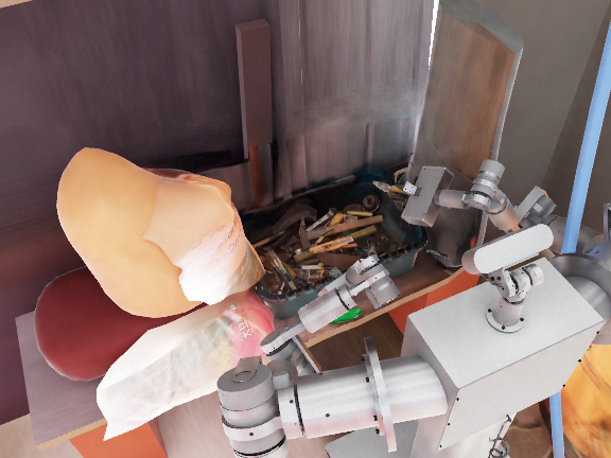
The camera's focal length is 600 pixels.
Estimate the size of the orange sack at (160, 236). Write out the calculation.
Actual size ≈ 46.8 cm
Endpoints: (120, 155), (195, 306)
Size in the image = sqrt((195 - 120)^2 + (306 - 155)^2) = 169 px
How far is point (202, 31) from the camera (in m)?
1.635
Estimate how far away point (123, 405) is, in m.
1.660
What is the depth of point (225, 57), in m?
1.723
